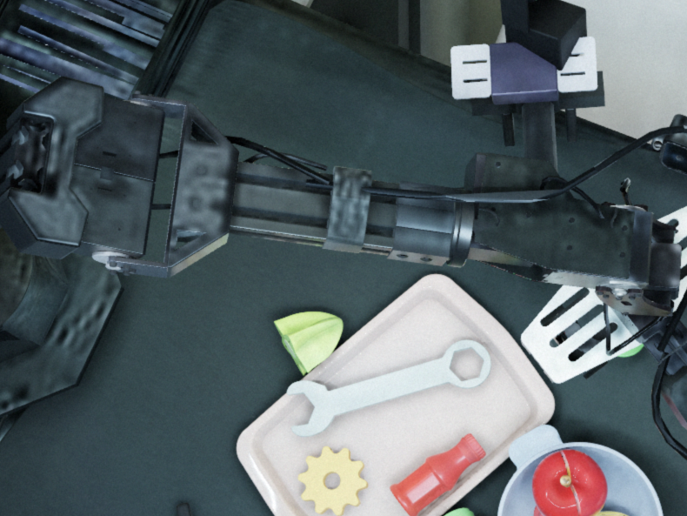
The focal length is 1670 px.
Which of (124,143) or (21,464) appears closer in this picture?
(124,143)

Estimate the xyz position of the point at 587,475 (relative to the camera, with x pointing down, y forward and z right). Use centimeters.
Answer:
(15.5, 119.2, 17.4)

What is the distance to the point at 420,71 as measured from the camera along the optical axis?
1.364m

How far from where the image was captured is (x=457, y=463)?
125.4cm

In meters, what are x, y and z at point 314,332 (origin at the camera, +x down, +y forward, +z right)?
(0.058, 1.291, -0.022)

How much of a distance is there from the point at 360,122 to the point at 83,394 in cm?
31.3

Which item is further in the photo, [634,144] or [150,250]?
[150,250]

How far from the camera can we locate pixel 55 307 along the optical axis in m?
1.318

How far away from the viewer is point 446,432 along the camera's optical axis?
4.215 ft

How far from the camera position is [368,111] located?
136.2cm

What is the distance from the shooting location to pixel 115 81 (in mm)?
1407

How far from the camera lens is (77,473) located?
1329mm

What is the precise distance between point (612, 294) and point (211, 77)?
502mm

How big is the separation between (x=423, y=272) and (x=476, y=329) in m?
0.065

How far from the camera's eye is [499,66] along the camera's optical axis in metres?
1.204

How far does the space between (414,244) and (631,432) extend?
1.192ft

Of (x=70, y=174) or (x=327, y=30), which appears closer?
(x=70, y=174)
